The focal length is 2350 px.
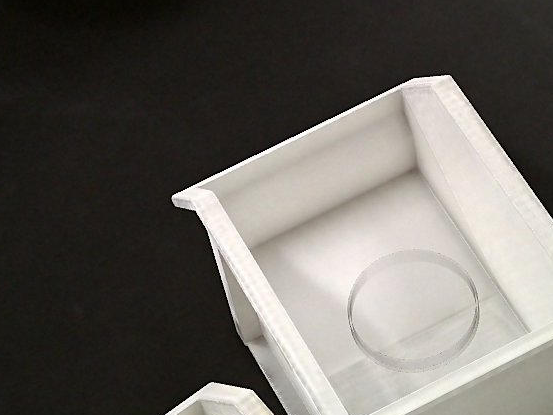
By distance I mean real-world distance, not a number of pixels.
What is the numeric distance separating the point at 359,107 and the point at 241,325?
0.142 metres

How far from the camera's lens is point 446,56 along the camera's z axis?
1441mm

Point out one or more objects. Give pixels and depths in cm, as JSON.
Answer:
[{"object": "glass dish", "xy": [412, 297], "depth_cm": 134.3}]

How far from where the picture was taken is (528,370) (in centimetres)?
122.0

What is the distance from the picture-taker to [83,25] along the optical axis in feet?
4.892

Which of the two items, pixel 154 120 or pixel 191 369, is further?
pixel 154 120

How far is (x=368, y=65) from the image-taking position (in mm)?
1445

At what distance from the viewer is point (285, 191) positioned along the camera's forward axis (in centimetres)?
135.7

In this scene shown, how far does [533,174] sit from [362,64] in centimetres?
13.4

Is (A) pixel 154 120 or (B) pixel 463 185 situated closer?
(B) pixel 463 185

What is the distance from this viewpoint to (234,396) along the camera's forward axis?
47.34 inches

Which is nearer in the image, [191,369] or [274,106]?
[191,369]

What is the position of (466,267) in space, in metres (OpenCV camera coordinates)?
(0.109, 0.034, 1.351)

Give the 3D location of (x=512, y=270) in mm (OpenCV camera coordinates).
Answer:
(130, 35, 1297)

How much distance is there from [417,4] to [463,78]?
0.065m

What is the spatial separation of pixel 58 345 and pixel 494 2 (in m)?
0.347

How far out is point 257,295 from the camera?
4.021 ft

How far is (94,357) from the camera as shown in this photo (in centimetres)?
135.4
